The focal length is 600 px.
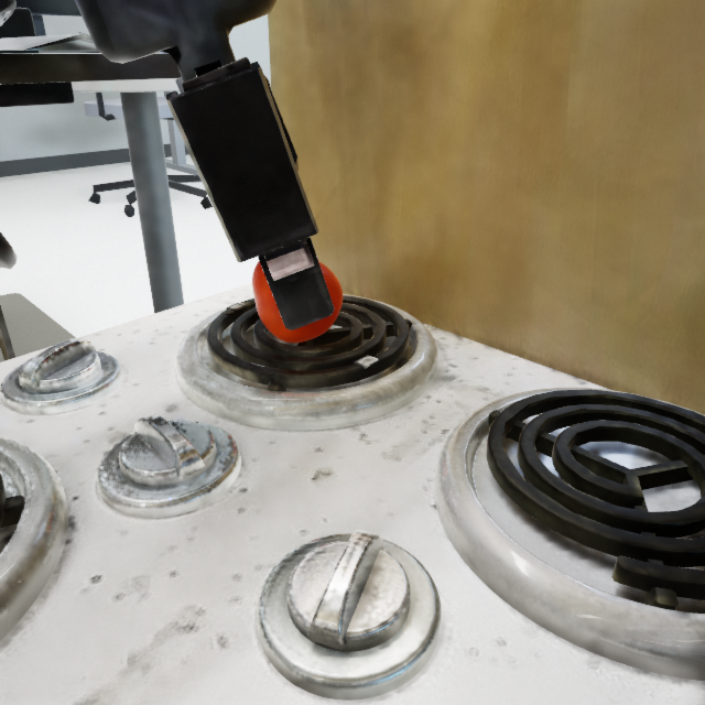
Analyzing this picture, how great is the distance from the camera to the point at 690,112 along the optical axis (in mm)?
230

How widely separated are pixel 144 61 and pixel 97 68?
35mm

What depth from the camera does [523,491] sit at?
0.636ft

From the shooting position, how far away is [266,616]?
16.5cm

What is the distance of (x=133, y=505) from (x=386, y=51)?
254 mm

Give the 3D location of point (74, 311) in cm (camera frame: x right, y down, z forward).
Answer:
(-83.9, -12.5, 180.6)

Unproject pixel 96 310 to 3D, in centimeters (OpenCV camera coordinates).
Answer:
(-77.6, -12.9, 181.4)

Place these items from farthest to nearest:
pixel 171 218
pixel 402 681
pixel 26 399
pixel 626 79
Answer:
1. pixel 171 218
2. pixel 26 399
3. pixel 626 79
4. pixel 402 681

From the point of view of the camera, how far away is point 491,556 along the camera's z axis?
0.591 ft

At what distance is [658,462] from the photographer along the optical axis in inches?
8.90

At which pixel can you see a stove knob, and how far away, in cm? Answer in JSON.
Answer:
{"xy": [76, 366], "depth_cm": 28.1}

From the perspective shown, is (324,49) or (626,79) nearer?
(626,79)

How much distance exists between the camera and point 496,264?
310mm

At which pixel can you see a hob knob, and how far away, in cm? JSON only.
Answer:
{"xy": [333, 615], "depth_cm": 15.3}

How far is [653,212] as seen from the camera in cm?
25.0

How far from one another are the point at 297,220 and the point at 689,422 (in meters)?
0.170

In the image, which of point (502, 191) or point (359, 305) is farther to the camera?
point (359, 305)

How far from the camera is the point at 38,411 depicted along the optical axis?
265mm

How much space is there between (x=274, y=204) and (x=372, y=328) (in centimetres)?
12.2
